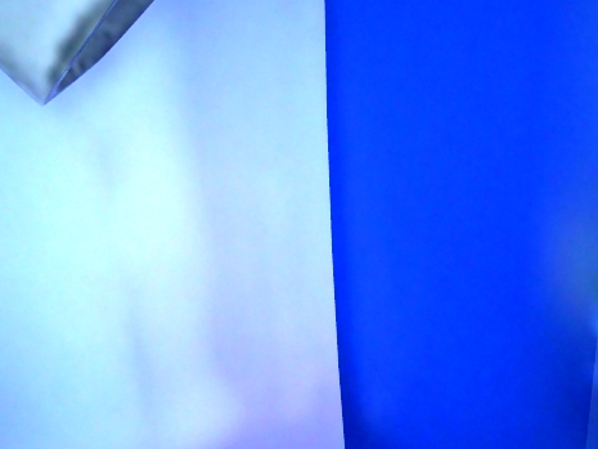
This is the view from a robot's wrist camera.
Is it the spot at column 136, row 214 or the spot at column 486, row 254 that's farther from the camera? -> the spot at column 136, row 214
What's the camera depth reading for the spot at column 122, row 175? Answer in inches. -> about 6.8 inches
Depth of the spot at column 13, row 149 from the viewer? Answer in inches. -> about 6.3 inches
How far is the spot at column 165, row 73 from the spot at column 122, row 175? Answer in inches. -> about 1.4 inches
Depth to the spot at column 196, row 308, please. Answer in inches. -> about 7.7 inches
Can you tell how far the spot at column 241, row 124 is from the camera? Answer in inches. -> about 7.2 inches
